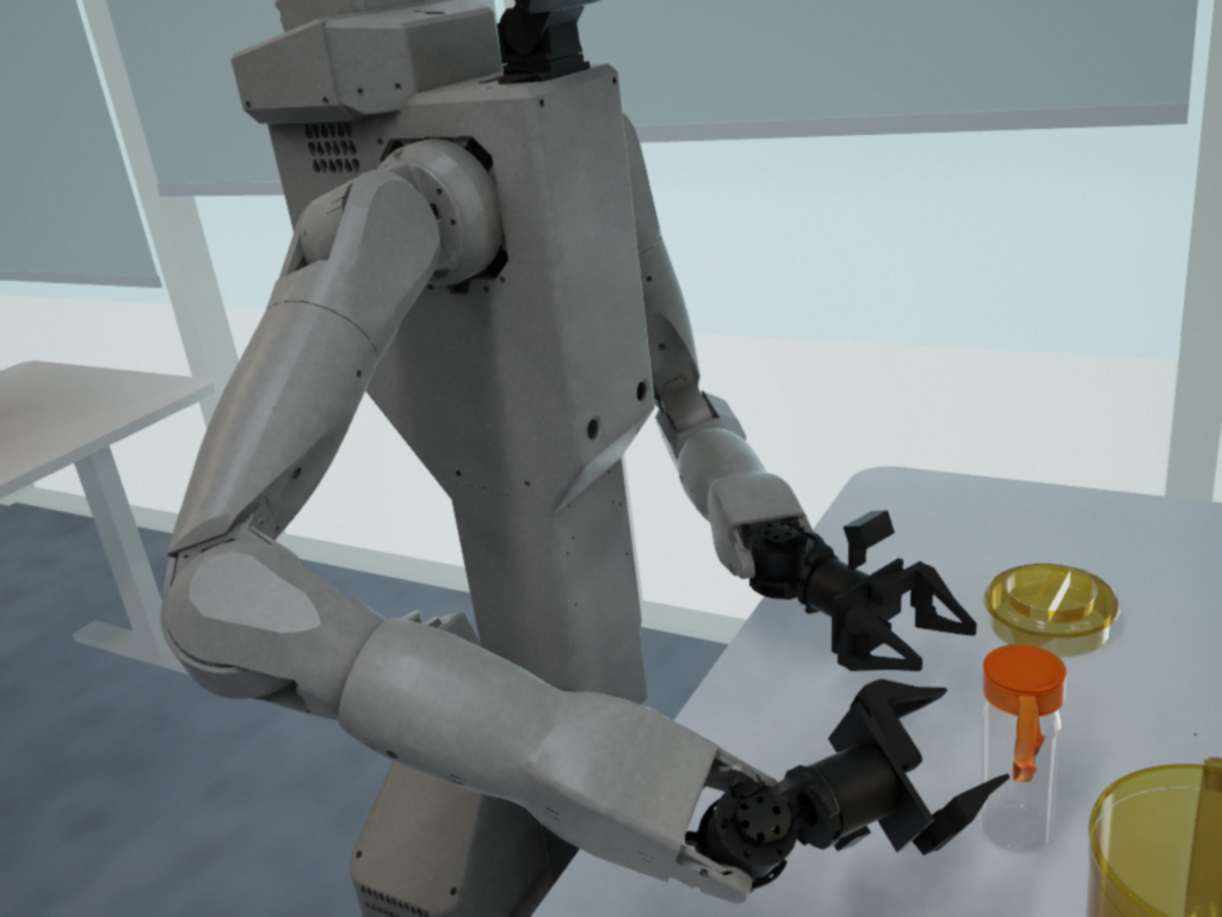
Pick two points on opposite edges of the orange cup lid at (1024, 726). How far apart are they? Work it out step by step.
Real size ≈ 12.1 cm
Opposite edges: (1024, 644), (1024, 782)
Size in the image = 782 - 644 = 138 px
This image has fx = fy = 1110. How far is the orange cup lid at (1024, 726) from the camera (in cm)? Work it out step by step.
Distance from the camera = focal length × real size / size in the image = 1110 × 12.1 / 138 = 97.3 cm
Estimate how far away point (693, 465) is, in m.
1.410
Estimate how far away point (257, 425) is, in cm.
93.7
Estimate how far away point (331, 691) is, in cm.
83.9
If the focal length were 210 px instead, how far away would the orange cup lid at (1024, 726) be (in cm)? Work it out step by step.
Distance from the camera = focal length × real size / size in the image = 210 × 12.1 / 138 = 18.4 cm
